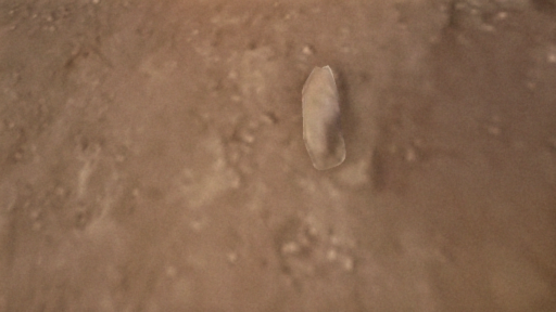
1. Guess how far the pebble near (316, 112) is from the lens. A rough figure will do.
0.07 metres
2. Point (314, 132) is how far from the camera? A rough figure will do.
0.07 metres
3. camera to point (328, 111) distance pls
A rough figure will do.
0.08 metres
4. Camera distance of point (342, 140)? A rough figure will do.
0.08 metres
